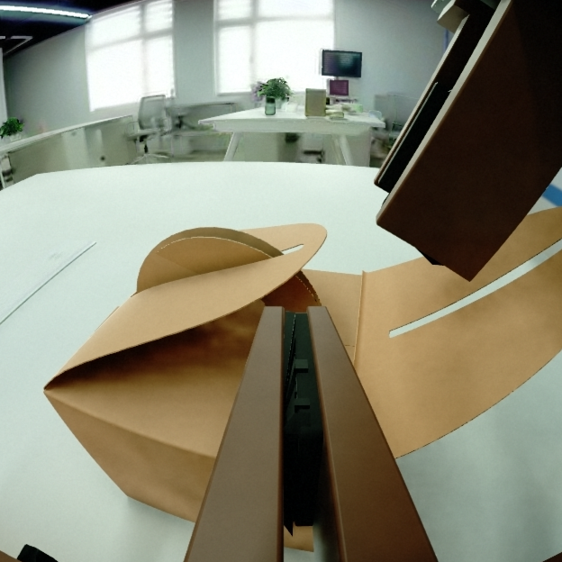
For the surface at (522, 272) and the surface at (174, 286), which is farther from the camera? surface at (522, 272)
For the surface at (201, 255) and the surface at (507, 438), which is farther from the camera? surface at (507, 438)
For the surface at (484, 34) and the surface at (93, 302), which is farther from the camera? surface at (93, 302)
